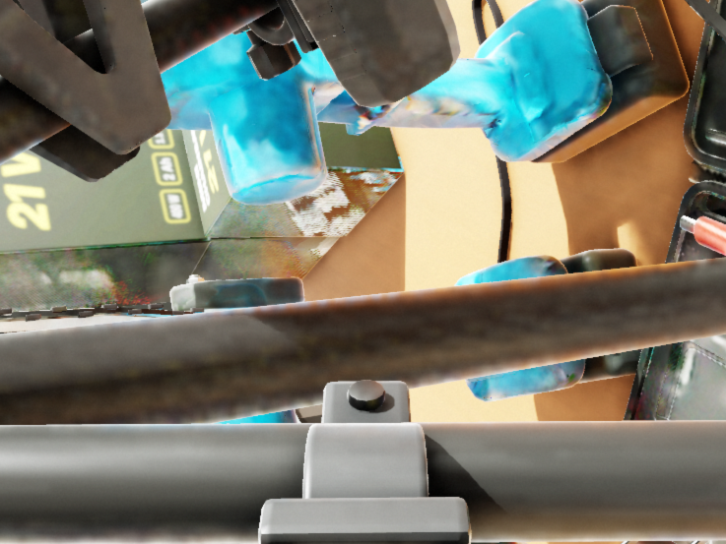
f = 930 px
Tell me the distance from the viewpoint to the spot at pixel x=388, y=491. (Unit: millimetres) 103 mm
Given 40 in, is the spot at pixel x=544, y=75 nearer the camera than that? yes
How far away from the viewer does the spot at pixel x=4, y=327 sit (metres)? 0.358 m
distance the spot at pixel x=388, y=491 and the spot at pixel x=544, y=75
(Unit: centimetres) 42.8 cm
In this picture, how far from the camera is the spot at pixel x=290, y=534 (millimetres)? 91 mm
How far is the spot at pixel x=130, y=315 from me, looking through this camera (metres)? 0.388 m
